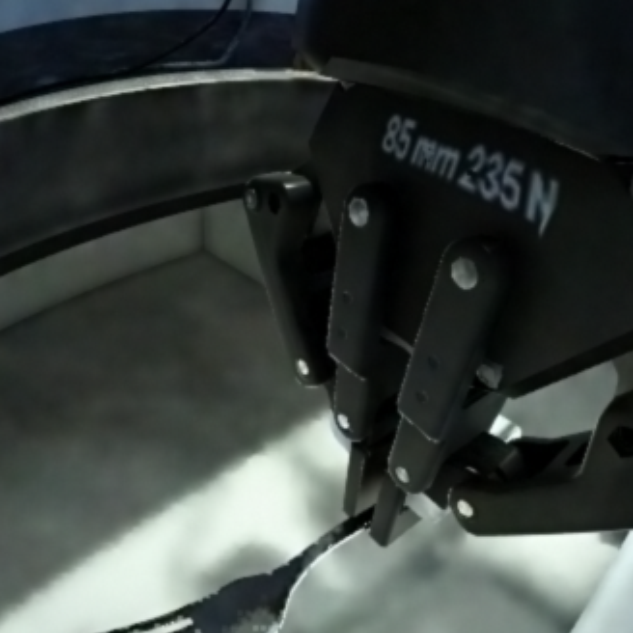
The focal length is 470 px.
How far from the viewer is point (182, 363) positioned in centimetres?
30.5

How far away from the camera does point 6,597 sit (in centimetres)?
15.8

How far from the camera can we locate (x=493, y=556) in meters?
0.178

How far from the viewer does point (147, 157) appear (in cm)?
13.9

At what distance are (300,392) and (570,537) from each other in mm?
174

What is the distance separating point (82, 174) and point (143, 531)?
0.154m

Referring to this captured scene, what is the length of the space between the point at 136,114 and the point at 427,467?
130 mm

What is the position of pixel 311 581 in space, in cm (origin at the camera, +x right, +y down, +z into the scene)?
(-0.6, 10.8, 17.2)

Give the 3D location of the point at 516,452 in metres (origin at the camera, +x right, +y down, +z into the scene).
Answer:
(0.046, 0.031, 0.098)

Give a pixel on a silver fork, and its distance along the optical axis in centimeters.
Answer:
(242,614), 11.4 centimeters

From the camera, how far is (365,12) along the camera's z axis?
45 mm

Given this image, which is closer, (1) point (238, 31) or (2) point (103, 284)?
(2) point (103, 284)

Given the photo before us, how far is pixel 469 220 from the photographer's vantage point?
0.241 ft

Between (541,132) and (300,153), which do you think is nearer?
(541,132)

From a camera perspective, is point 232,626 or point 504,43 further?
point 232,626

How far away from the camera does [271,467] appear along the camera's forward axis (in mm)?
228

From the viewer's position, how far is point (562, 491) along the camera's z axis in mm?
67

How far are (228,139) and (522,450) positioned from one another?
0.442 feet
